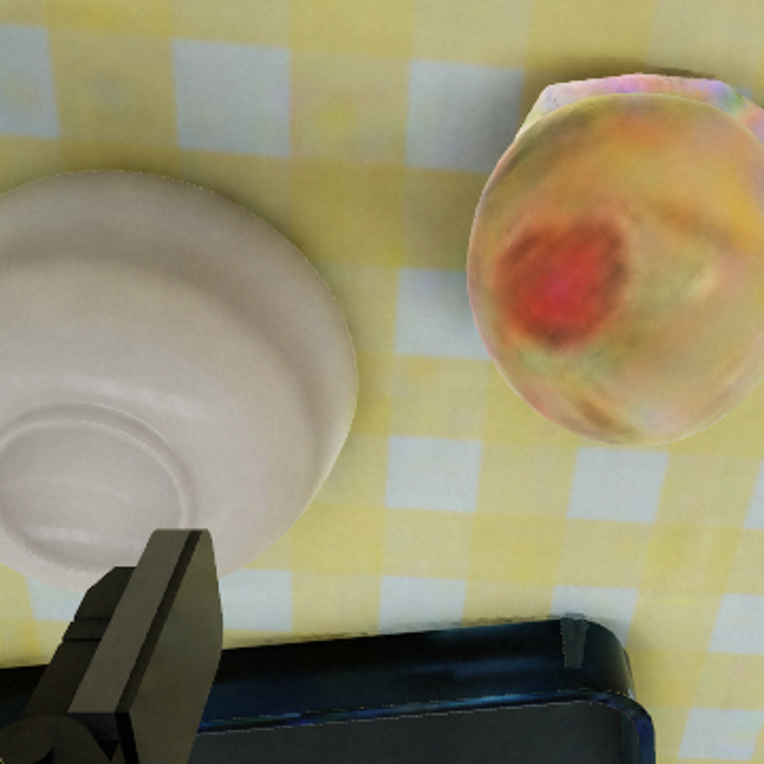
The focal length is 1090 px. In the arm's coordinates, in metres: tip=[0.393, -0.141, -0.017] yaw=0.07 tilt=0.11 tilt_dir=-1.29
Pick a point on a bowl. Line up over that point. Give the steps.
Bowl: at (90, 391)
Going straight down, the gripper lands at: (499, 290)
Gap right in the picture ≈ -0.090 m
Gap up in the picture ≈ -0.025 m
Picture right, in the arm's axes = (cos(yaw), sin(yaw)) = (cos(0.07), sin(0.07)) = (0.998, 0.070)
Picture up, in the arm's axes = (-sin(yaw), cos(yaw)) = (-0.070, 0.998)
Move = gap right * picture right + gap up * picture up = -0.090 * (0.998, 0.070) + (-0.025) * (-0.070, 0.998) = (-0.088, -0.031) m
New position = tip + move = (0.393, -0.141) + (-0.088, -0.031) = (0.305, -0.172) m
Length of the move = sqrt((-0.088)^2 + (-0.031)^2) = 0.093 m
Lined up before the move (within 0.02 m)? 0.093 >= 0.02, so no
